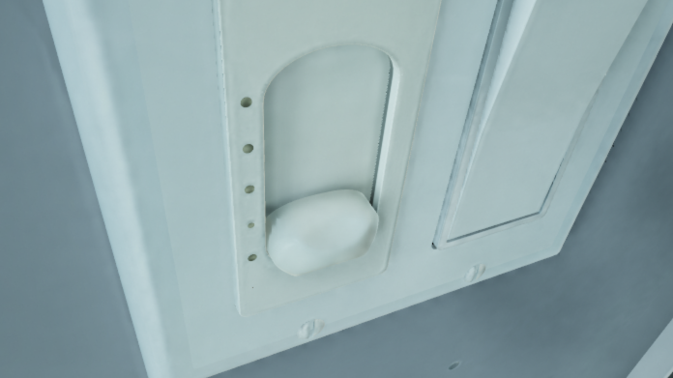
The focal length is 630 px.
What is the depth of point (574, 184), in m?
0.156
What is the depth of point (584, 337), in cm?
26.6
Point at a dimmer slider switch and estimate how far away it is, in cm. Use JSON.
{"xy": [343, 222], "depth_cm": 11.3}
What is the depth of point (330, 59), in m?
0.095
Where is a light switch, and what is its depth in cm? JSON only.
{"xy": [529, 137], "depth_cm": 12.9}
